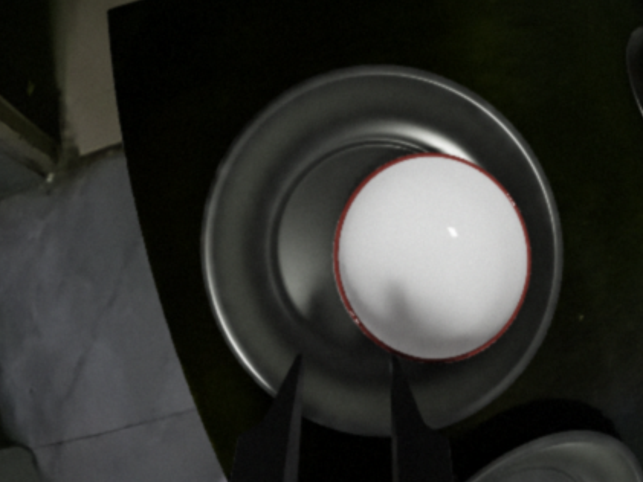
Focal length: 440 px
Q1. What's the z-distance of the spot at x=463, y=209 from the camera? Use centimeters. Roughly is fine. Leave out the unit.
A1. 20

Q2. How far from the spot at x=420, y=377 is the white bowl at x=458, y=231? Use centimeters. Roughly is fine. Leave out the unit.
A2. 7

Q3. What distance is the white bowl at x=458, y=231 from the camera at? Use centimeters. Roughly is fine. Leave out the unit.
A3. 20

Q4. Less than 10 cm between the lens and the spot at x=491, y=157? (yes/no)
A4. no

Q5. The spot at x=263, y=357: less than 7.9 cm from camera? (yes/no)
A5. no

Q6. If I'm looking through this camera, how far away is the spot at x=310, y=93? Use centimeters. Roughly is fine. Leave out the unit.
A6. 19

